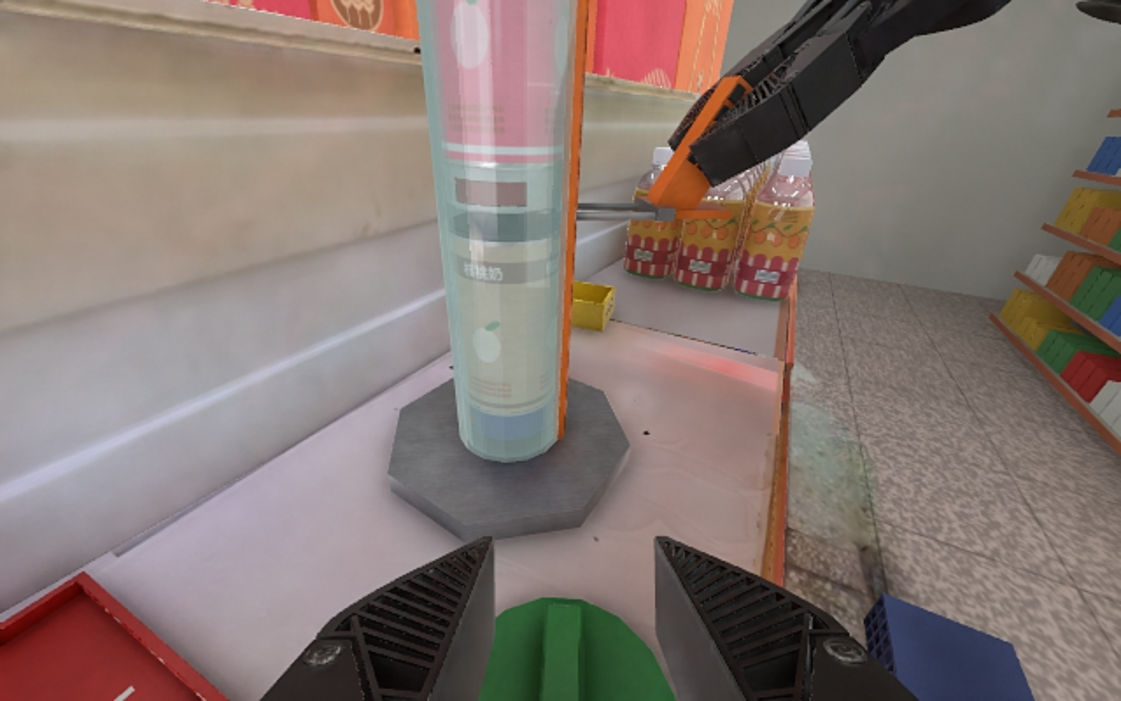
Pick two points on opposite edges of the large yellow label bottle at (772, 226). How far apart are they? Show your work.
True size ~ 6.9 cm
Edges: (750, 220), (807, 236)
Size in the image = sqrt((807 - 750)**2 + (236 - 220)**2) = 59 px
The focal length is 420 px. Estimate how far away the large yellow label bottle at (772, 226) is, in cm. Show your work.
Depth = focal length * true size / size in the image = 420 * 6.9 / 59 = 49.1 cm
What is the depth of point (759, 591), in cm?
9.0
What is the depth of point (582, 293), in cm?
51.6
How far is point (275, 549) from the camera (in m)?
0.23
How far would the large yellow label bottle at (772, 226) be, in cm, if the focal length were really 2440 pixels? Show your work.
Depth = focal length * true size / size in the image = 2440 * 6.9 / 59 = 285.4 cm
